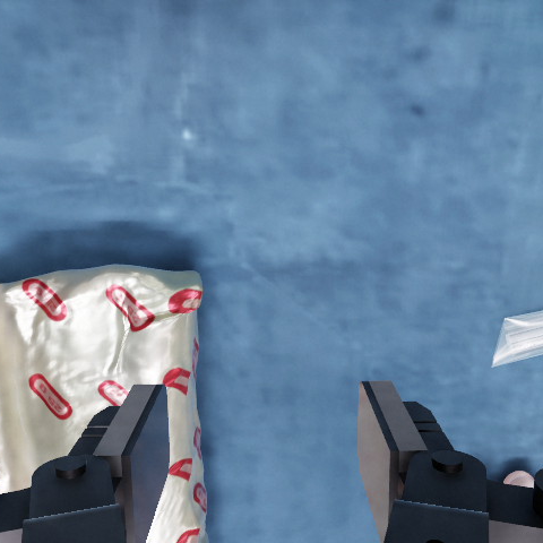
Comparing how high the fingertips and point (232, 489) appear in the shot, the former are higher.
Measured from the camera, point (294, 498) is 31.1 cm away.
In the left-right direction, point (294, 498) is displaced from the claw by 1.3 cm right.
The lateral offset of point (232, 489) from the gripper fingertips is 1.6 cm left.
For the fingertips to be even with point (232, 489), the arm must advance 14.3 cm.
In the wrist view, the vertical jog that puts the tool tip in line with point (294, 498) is 10.0 cm down.
